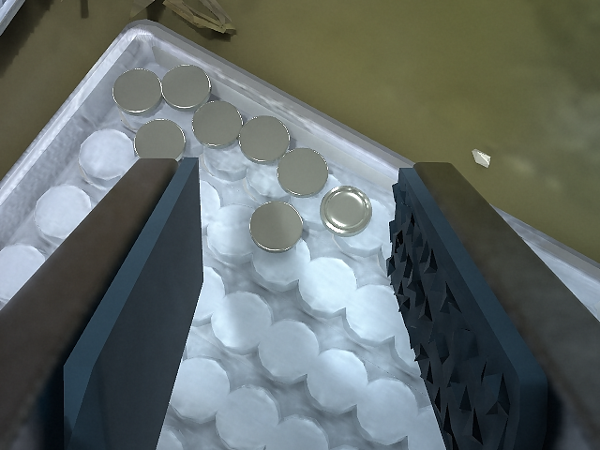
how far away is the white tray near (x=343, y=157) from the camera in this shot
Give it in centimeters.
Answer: 14.2
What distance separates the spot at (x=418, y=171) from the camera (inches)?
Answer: 3.5
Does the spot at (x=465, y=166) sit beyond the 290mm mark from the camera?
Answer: No.
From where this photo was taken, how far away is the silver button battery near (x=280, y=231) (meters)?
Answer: 0.133
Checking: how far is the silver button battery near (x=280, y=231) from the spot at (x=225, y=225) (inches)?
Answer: 0.5
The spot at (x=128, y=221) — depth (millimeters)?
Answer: 67
